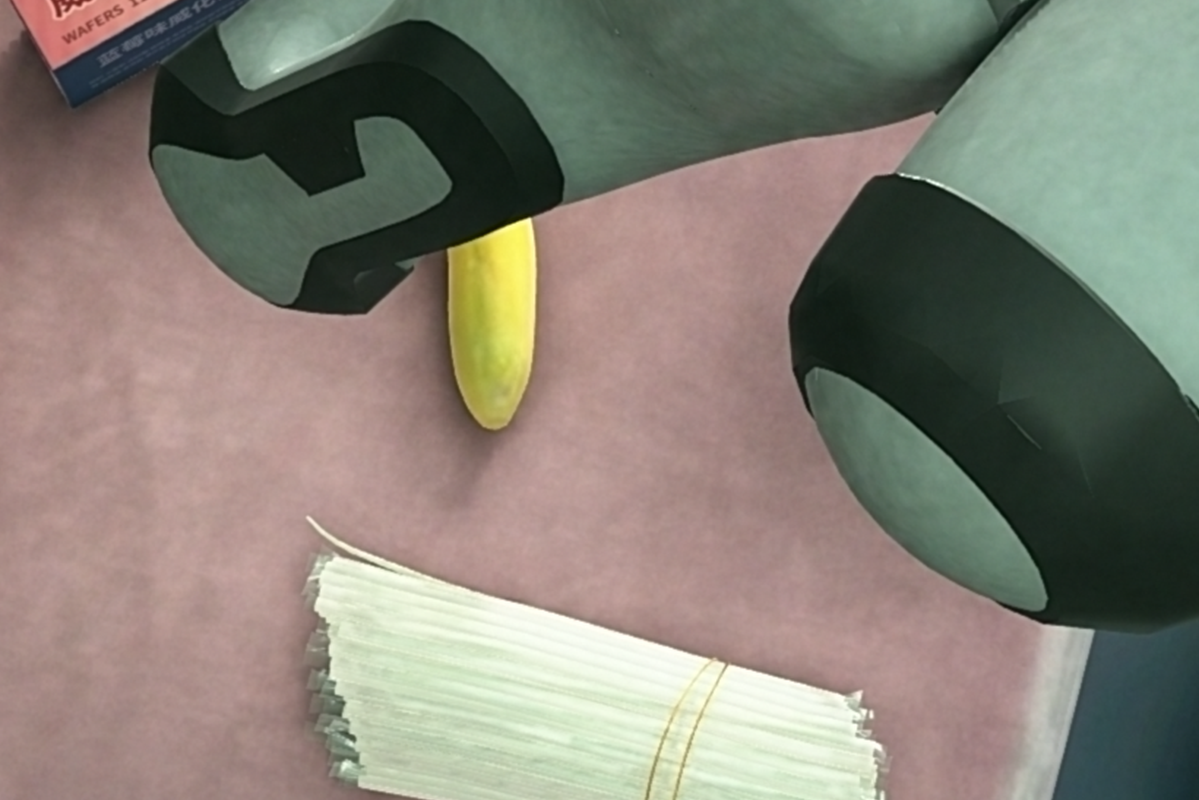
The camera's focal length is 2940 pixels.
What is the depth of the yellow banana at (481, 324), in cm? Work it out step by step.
Physical size ≈ 3.6 cm
Endpoints: (449, 325), (533, 323)
Size in pixels = √((533 − 449)² + (325 − 323)²) = 84 px
Depth = focal length × physical size / size in pixels = 2940 × 3.6 / 84 = 126.0 cm
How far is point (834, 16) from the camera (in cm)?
61.0
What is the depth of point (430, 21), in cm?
74.0
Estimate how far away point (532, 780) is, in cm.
117.2
